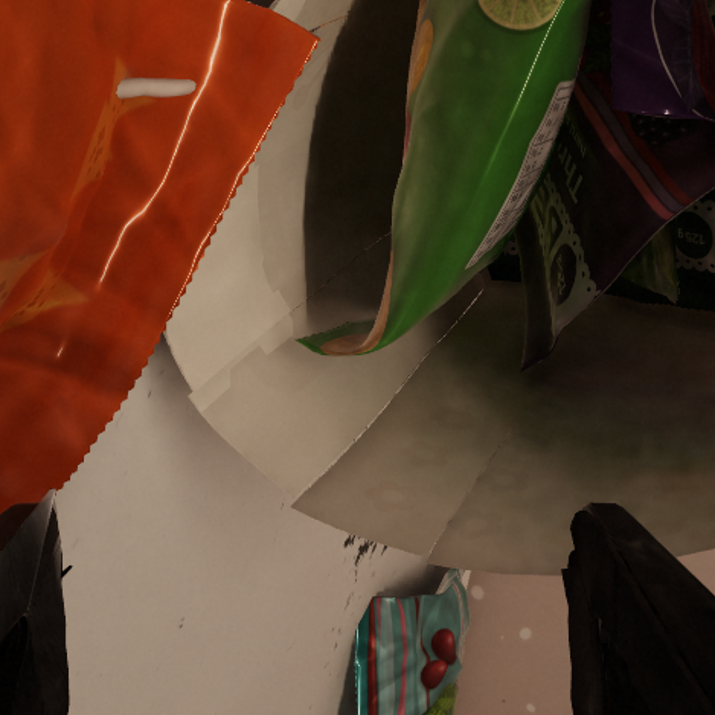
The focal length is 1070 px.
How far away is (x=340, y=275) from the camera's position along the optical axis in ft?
1.15

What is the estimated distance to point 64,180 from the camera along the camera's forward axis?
0.18m

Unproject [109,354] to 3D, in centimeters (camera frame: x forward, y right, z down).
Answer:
(21.6, -5.0, -0.1)

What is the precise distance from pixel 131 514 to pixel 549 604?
0.48 metres

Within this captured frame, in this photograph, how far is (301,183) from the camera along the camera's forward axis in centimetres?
33.6

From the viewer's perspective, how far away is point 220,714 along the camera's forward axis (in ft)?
1.42

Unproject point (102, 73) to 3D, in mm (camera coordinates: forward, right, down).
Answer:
(184, -45, -50)

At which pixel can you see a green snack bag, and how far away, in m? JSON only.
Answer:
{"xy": [494, 113], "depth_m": 0.259}

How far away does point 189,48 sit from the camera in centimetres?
20.8

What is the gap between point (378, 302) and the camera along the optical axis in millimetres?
364

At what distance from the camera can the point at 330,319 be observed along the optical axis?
338 millimetres

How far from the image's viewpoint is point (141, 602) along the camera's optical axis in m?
0.35
